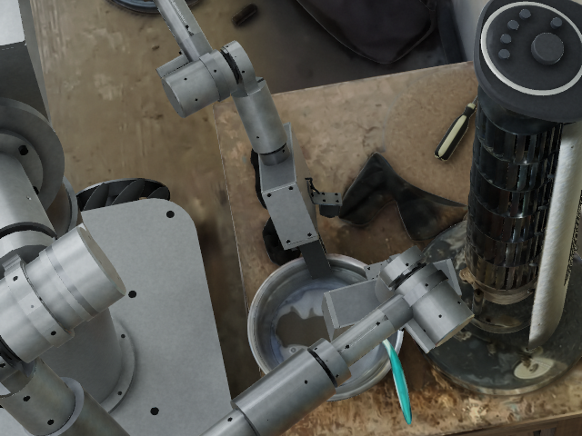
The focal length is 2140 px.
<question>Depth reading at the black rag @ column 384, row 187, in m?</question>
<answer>2.71</answer>
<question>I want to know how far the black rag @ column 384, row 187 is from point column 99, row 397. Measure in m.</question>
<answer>0.61</answer>
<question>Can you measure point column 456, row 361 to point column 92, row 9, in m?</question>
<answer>1.34</answer>
